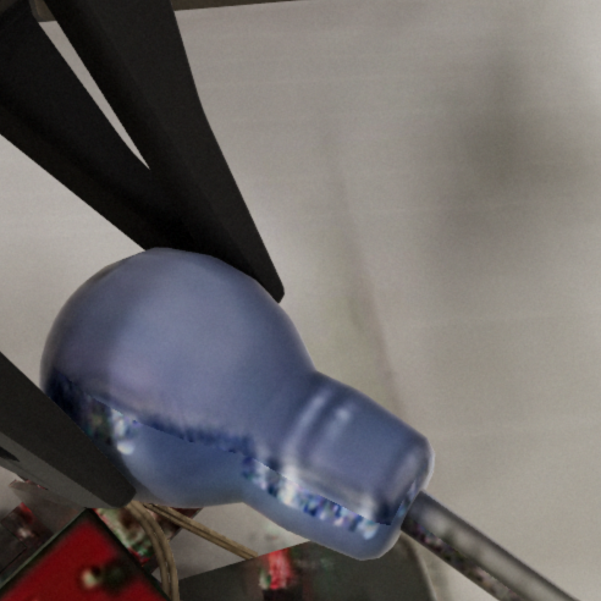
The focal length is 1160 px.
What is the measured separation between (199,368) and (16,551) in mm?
110

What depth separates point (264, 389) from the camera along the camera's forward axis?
0.16m

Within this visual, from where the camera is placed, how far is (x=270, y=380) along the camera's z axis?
0.16m

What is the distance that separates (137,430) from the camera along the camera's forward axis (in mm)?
159

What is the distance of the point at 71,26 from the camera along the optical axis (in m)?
0.16

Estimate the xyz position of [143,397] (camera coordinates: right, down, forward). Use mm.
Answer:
(-21, 13, 158)

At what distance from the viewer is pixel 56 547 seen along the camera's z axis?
0.688 feet

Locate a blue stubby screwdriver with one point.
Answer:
[359, 478]

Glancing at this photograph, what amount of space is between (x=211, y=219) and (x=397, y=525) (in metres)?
0.05

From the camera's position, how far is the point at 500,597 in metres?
0.16

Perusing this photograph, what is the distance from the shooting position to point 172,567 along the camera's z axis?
9.01 inches

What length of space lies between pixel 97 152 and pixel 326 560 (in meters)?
0.11

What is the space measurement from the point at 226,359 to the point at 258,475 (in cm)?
1.7

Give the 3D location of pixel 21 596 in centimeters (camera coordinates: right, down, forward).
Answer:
(-4.8, 5.2, 20.6)

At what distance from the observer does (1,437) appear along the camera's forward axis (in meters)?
0.15
